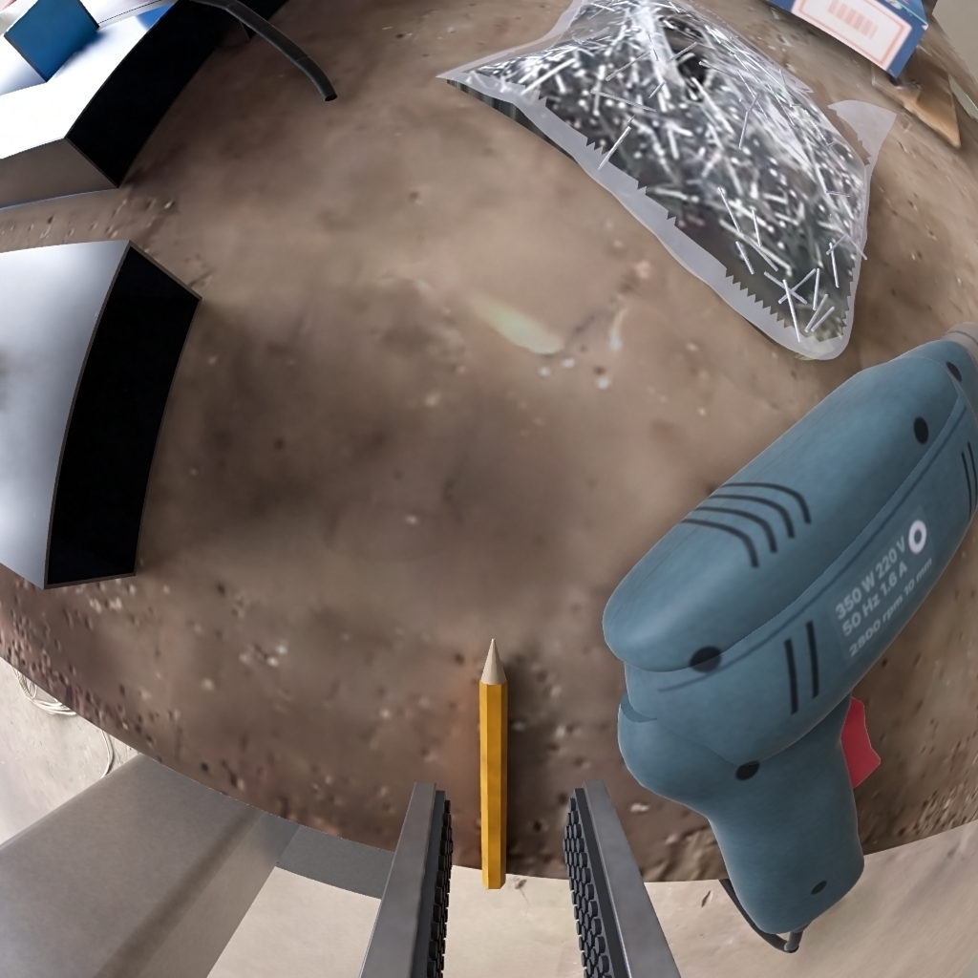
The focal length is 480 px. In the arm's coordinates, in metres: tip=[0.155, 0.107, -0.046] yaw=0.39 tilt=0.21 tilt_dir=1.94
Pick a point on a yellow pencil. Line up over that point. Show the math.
Yellow pencil: pixel (492, 717)
Going straight down, the gripper lands at: (504, 756)
Offset right in the image: about -0.003 m
Offset up in the image: about 0.013 m
Image right, in the arm's axes = (cos(yaw), sin(yaw)) = (cos(0.39), sin(0.39)) = (0.925, 0.380)
Image up, in the arm's axes = (-sin(yaw), cos(yaw)) = (-0.380, 0.925)
Move = offset right * image right + offset up * image up = -0.003 * (0.925, 0.380) + 0.013 * (-0.380, 0.925) = (-0.008, 0.011) m
New position = tip + move = (0.155, 0.107) + (-0.008, 0.011) = (0.147, 0.118) m
Length of the move = sqrt((-0.008)^2 + 0.011^2) = 0.014 m
Lined up before the move (within 0.02 m)? 0.014 < 0.02, so yes
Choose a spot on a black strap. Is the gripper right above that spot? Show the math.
Black strap: pixel (293, 55)
Going straight down, the gripper lands at: (504, 756)
Offset right in the image: about -0.082 m
Offset up in the image: about 0.248 m
Image right, in the arm's axes = (cos(yaw), sin(yaw)) = (cos(0.39), sin(0.39)) = (0.925, 0.380)
Image up, in the arm's axes = (-sin(yaw), cos(yaw)) = (-0.380, 0.925)
Move = offset right * image right + offset up * image up = -0.082 * (0.925, 0.380) + 0.248 * (-0.380, 0.925) = (-0.170, 0.198) m
New position = tip + move = (0.155, 0.107) + (-0.170, 0.198) = (-0.015, 0.305) m
Length of the move = sqrt((-0.170)^2 + 0.198^2) = 0.261 m
Lined up (within 0.02 m)? 0.261 >= 0.02, so no
